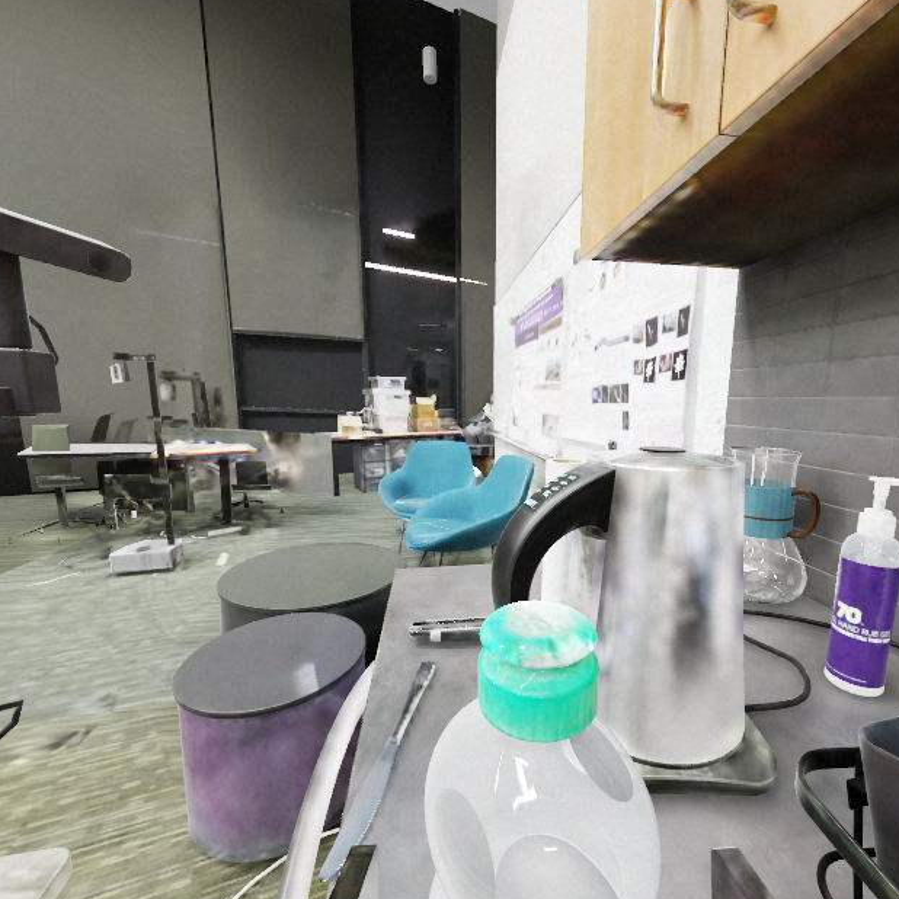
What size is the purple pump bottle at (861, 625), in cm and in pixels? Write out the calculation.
Actual size: about 15.5 cm
Edge pixels: (851, 692), (875, 538)
Size in pixels = sqrt((875 - 851)^2 + (692 - 538)^2) = 156 px
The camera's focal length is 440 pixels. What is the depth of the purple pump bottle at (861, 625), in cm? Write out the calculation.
Distance = focal length * actual size / size in pixels = 440 * 15.5 / 156 = 43.7 cm
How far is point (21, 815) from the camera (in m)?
1.218
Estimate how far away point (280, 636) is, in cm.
135.9
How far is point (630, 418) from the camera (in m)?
1.483
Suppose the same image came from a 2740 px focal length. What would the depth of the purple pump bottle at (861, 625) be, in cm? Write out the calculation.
Distance = focal length * actual size / size in pixels = 2740 * 15.5 / 156 = 272.2 cm
